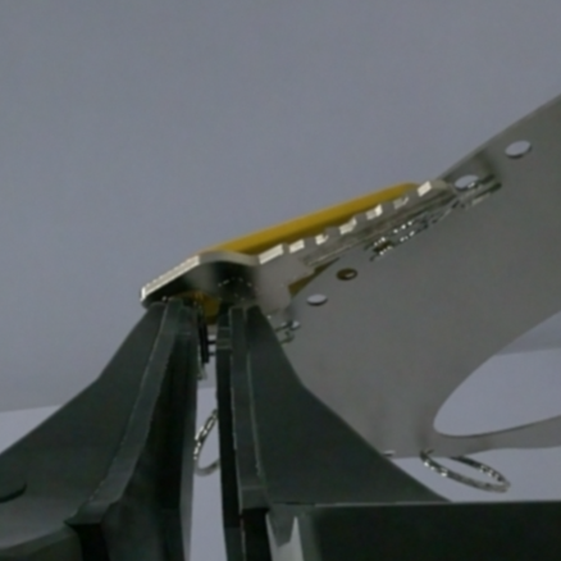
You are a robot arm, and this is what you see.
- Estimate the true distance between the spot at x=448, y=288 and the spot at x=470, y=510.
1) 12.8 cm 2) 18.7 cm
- 1
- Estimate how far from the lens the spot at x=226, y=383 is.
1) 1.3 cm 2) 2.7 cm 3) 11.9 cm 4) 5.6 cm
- 3
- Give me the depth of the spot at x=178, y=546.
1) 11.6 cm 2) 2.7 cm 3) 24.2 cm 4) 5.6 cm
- 1
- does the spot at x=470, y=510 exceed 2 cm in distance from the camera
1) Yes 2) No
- 1
